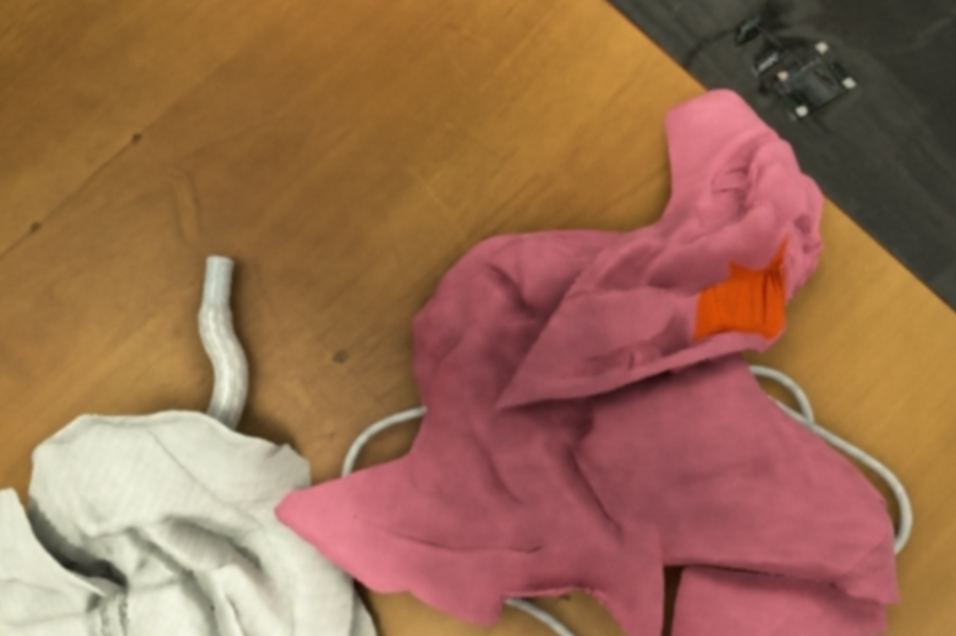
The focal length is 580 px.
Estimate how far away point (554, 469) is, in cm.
23.3
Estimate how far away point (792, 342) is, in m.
0.274
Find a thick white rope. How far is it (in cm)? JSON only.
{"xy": [216, 307], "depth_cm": 26.6}
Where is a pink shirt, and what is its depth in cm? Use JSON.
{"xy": [585, 425], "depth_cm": 23.9}
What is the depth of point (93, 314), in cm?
28.1
